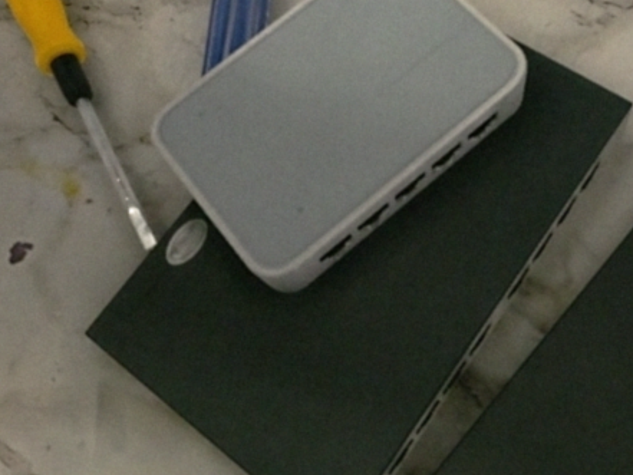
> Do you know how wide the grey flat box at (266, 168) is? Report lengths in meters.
0.071 metres
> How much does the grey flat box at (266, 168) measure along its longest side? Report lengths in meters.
0.104 metres
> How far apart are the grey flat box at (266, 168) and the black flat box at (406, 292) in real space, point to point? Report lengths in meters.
0.056 metres
